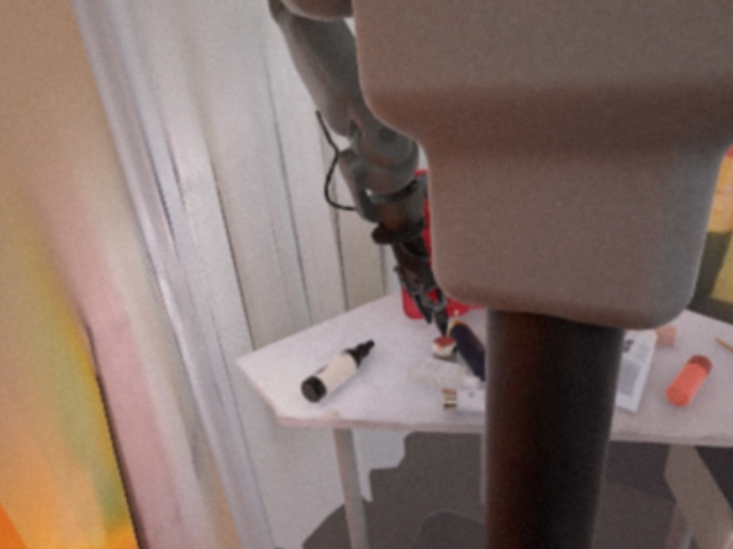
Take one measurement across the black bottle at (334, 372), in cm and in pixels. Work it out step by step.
Physical size ≈ 11.7 cm
Edges: (305, 396), (360, 352)
Apparent size = √((360 − 305)² + (396 − 352)²) = 70 px
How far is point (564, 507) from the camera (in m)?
0.501
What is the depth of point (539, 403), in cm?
45.0
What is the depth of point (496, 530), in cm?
56.6
